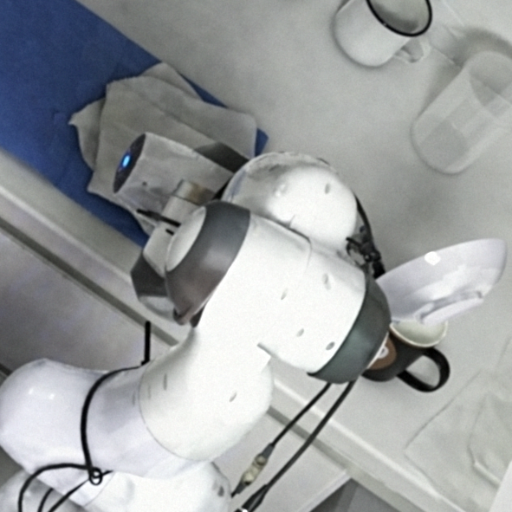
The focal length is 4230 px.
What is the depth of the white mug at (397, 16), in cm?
489.1
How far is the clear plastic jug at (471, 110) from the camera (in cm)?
477.2
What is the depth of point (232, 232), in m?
3.824
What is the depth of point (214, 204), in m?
3.848
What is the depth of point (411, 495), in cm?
464.5
